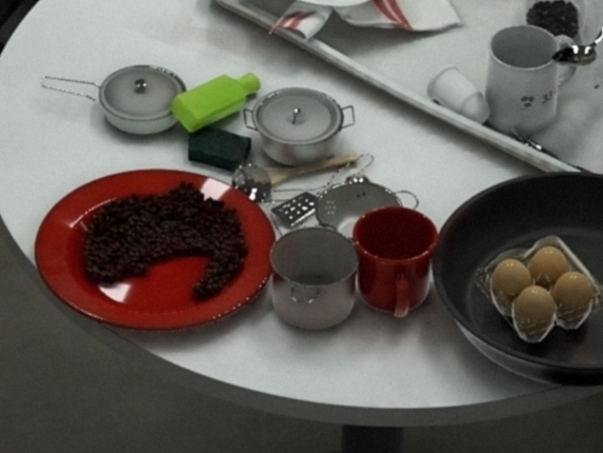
In terms of distance to the camera, between the point at (12, 326) and the spoon located at (573, 59) the larger belongs to the point at (12, 326).
Looking through the camera, the point at (244, 138) is about 454 cm away.
Measured from the camera, the point at (65, 412) is 527 cm away.
The point at (367, 109) sits 461 cm from the camera.
Given the point at (180, 446) and the point at (350, 333), the farther one from the lens is the point at (180, 446).
The estimated depth of the point at (521, 123) from the camera is 456 cm.
